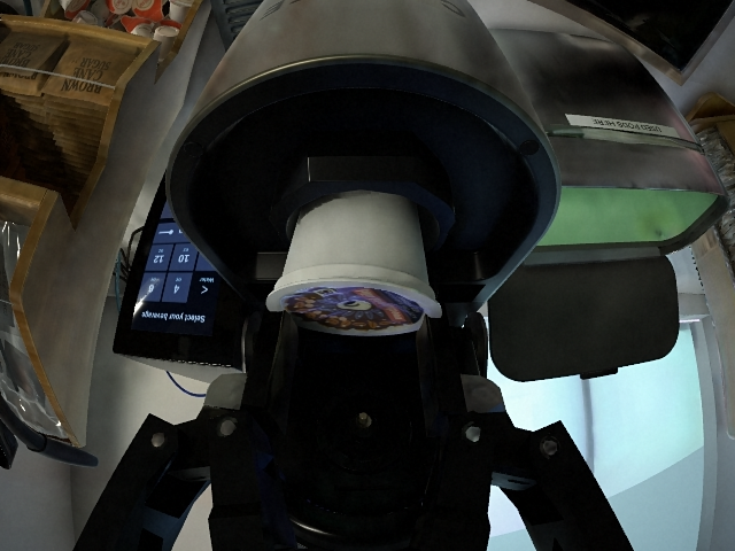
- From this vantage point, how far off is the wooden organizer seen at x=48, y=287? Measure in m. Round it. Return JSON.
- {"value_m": 0.11}
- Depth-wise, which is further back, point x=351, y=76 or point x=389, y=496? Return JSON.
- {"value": "point x=389, y=496"}
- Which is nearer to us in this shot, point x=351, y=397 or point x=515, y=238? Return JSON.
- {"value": "point x=515, y=238"}
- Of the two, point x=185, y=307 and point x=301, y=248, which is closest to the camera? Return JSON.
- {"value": "point x=301, y=248"}
